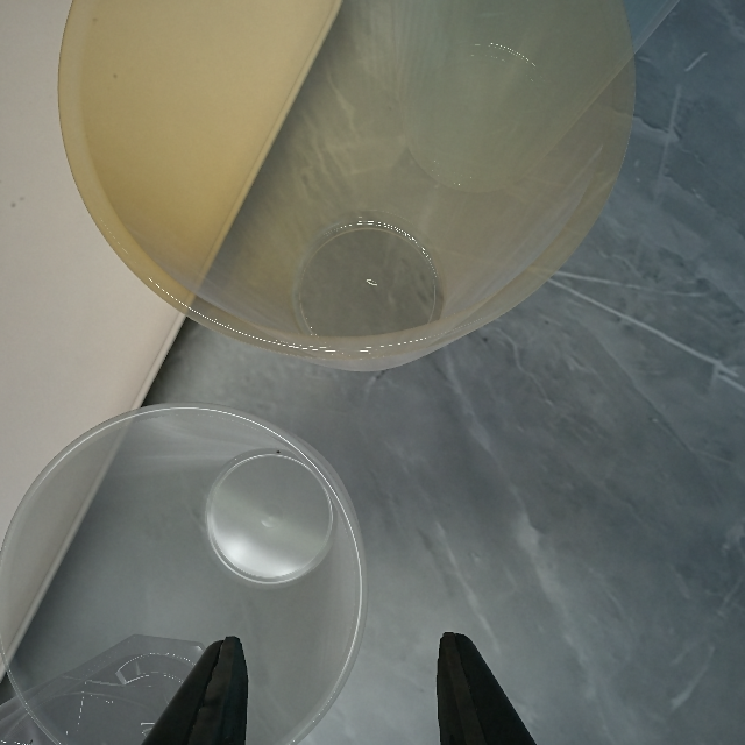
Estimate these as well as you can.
how far left right up down to get on pixel (738, 284)
[centimeters]
15.1 cm to the right, 2.8 cm up

Pixel (12, 128) sideways from the fingers: how far (centimeters)?
13.7 cm to the left

What is the projected distance from the fingertips to pixel (581, 693) along the approach direction (centimeters)?
7.0 cm

Calculate the gripper-frame translation, excluding approach, that aligns the gripper with pixel (581, 693). [centimeters]
8.3 cm to the right, 10.5 cm down

Measured only along the gripper's pointing direction, how far away from the fingertips is pixel (12, 128) (centimeters)?
18.3 cm

If the gripper moves 9 cm in the direction it points, is it still short of pixel (738, 284), or not?
yes

